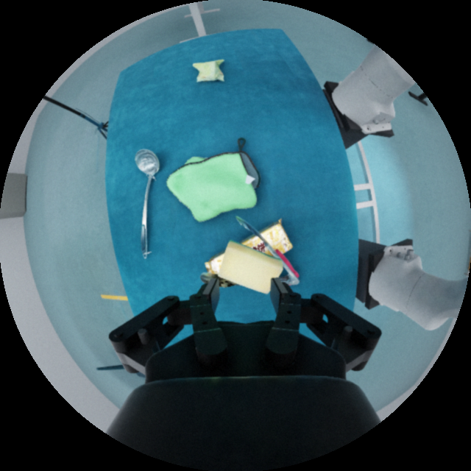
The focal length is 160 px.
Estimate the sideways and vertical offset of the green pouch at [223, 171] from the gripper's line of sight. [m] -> Approximately 0.04 m left and 0.16 m up.
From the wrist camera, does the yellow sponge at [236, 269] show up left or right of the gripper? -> Left, no doubt.
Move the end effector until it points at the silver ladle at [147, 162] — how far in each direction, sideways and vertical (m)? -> 0.24 m left and 0.21 m up, then it's aligned.
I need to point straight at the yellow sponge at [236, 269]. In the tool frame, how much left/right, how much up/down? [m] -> Aligning the claw with the yellow sponge at [236, 269] in the end effector's frame takes 0.01 m left and 0.02 m down.
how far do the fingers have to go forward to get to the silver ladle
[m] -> Around 0.20 m forward.
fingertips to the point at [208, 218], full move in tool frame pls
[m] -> The TCP reaches the point at [208, 218] after a tool-frame translation of 0.07 m left, 0.07 m up and 0.20 m forward.
